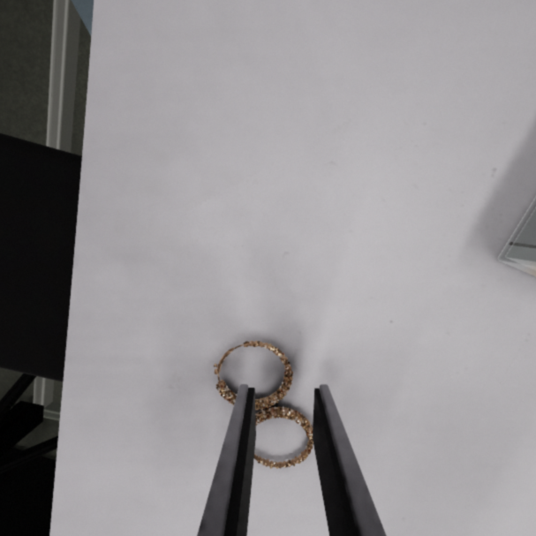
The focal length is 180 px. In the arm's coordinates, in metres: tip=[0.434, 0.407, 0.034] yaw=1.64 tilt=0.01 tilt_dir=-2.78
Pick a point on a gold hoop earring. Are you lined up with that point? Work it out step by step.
Gold hoop earring: pixel (272, 400)
Where the gripper would land: (282, 372)
Gap right in the image ≈ -0.005 m
Gap up in the image ≈ -0.015 m
Image right, in the arm's axes = (cos(yaw), sin(yaw)) = (cos(1.64), sin(1.64)) = (-0.069, 0.998)
Image up, in the arm's axes = (-sin(yaw), cos(yaw)) = (-0.998, -0.069)
Move = gap right × image right + gap up × image up = -0.005 × (-0.069, 0.998) + (-0.015) × (-0.998, -0.069) = (0.015, -0.004) m
New position = tip + move = (0.434, 0.407) + (0.015, -0.004) = (0.449, 0.403) m
Length of the move = √(0.015² + (-0.004)²) = 0.016 m
Lined up (within 0.02 m)? 0.016 < 0.02, so yes
